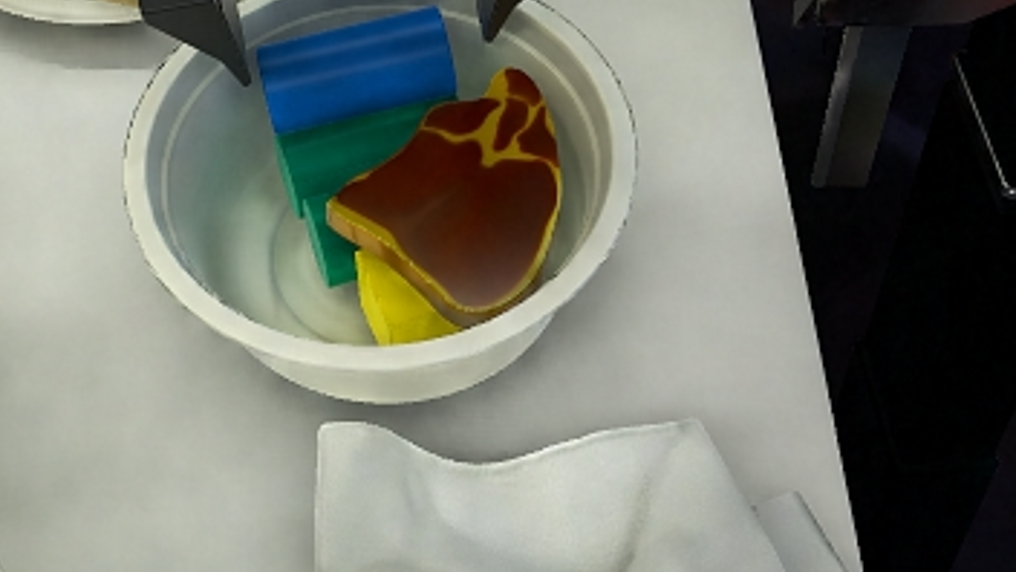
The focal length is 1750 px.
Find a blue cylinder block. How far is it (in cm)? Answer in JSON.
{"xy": [422, 56], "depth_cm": 54.6}
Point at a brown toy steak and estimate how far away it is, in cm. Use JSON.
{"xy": [463, 258], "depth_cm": 51.1}
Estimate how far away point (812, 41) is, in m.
1.577
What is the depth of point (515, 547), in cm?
48.3
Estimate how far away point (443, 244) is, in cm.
51.4
